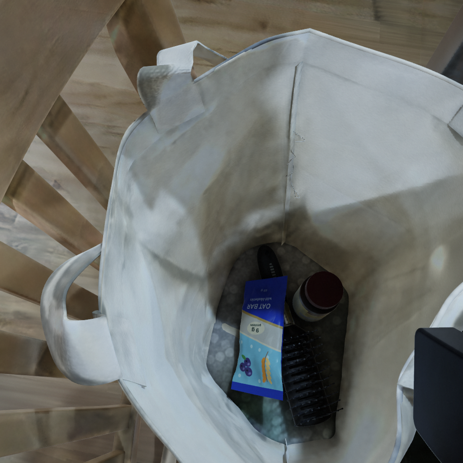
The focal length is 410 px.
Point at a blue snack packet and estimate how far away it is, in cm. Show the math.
Position in the image: (256, 358)
Opposite edges: (256, 395), (261, 279)
Size in pixels = sqrt((261 - 256)^2 + (395 - 279)^2) = 116 px
Real size: about 13.6 cm
Depth = focal length * real size / size in pixels = 410 * 13.6 / 116 = 48.1 cm
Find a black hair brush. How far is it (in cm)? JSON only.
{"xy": [296, 331], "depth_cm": 49.8}
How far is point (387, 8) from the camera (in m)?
1.34
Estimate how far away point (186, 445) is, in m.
0.23
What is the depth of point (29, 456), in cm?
88.2
